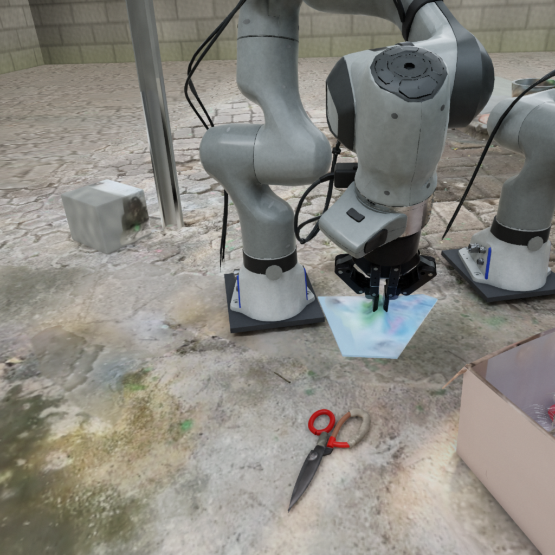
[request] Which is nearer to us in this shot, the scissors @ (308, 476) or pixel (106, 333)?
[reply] The scissors @ (308, 476) is in front.
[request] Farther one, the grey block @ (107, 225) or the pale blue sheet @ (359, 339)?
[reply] Probably the grey block.
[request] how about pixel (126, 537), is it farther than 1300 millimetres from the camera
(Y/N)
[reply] N.
